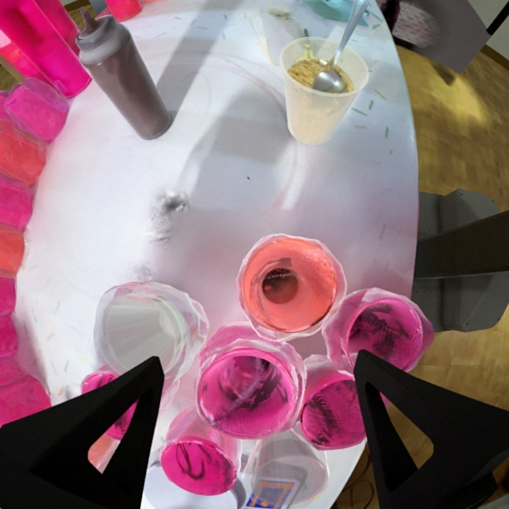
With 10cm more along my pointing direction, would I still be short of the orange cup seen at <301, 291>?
yes
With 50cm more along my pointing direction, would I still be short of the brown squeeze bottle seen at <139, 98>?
no
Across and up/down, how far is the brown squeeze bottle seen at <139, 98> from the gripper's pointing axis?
left by 14.6cm, then up by 17.3cm
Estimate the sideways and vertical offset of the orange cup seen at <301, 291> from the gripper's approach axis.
right by 5.0cm, then down by 5.6cm
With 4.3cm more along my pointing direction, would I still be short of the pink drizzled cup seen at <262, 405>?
yes
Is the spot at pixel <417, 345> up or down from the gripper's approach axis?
down
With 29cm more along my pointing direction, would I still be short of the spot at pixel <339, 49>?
no
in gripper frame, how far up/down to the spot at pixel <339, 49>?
up by 22.6cm
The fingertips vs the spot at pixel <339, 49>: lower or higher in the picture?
lower
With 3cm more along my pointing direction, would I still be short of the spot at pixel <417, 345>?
yes
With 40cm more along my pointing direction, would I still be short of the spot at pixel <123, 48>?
no
